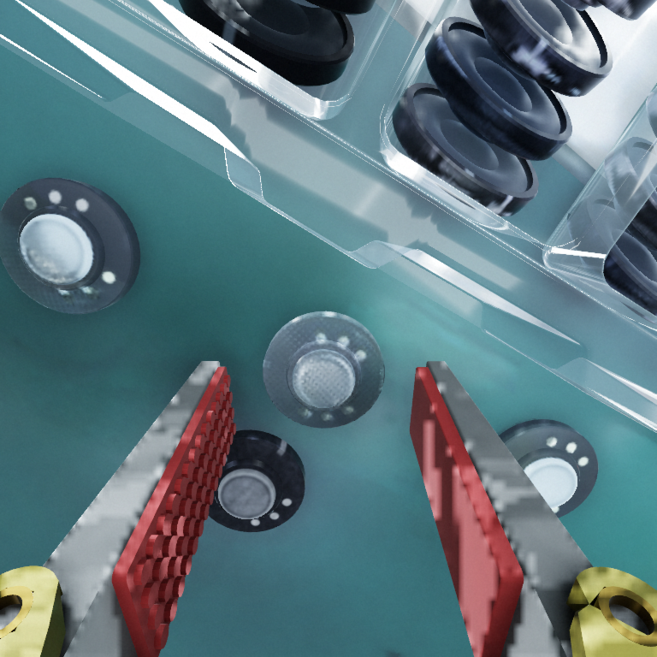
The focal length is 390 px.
Prompt: How far back from the lens is the spot at pixel (51, 193)? Roughly is fine.
Response: about 0.10 m

Prompt: Seen from the camera, which is farther off, the spot at pixel (85, 199) or the spot at pixel (198, 498)?
Response: the spot at pixel (85, 199)

Prompt: Would you say the spot at pixel (491, 511) sits under 0.03 m away from the camera? Answer yes or no.
Response: no

Prompt: In this picture, how far from the camera is the spot at pixel (550, 467)? Roughly is fine.
Response: about 0.12 m

Prompt: Do you think the spot at pixel (353, 343) or the spot at pixel (171, 443) is closer to the camera?
Response: the spot at pixel (171, 443)

Prompt: What is the direct line distance between the spot at pixel (198, 498) and the spot at pixel (550, 467)? Roughly is fine.
Response: about 0.10 m

